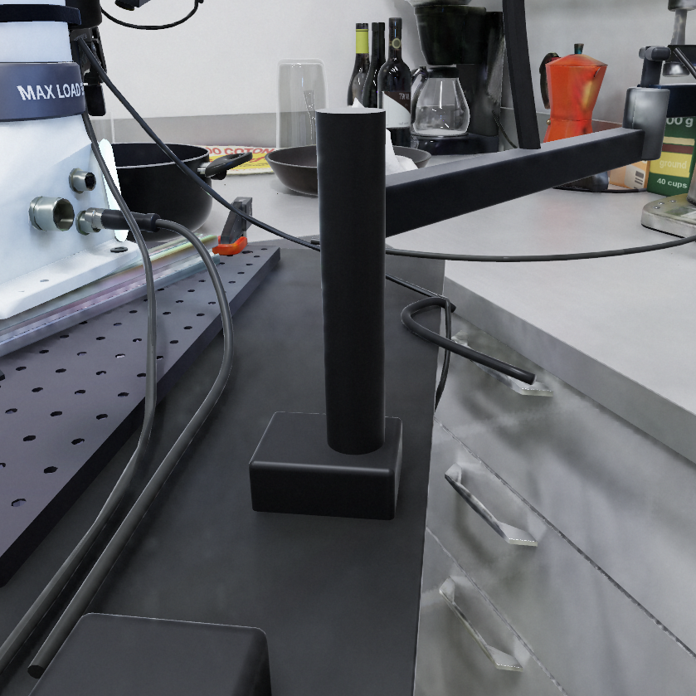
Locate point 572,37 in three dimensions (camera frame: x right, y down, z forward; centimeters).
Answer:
(47.9, -66.0, 148.1)

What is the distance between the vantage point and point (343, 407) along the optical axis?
30.7cm

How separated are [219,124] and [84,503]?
1.481 m

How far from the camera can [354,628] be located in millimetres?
256

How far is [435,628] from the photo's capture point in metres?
1.115

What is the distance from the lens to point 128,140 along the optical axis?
161.1cm

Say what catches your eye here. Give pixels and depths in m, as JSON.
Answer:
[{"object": "red moka pot", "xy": [572, 111], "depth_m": 1.282}, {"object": "glass coffee carafe", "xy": [439, 100], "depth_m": 1.685}]

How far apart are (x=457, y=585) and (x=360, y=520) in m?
0.767

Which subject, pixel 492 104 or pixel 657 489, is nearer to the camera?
pixel 657 489

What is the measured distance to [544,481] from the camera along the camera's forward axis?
769mm

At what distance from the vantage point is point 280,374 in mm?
452

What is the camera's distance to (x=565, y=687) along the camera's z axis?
800 mm

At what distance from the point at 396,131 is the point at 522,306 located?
90.2cm

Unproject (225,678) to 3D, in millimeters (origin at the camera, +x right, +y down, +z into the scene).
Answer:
(-34, 92, 198)

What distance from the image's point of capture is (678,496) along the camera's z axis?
58.9cm

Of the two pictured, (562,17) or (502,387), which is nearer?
(502,387)

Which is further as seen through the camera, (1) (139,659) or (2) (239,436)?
(2) (239,436)

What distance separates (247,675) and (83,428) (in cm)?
20.5
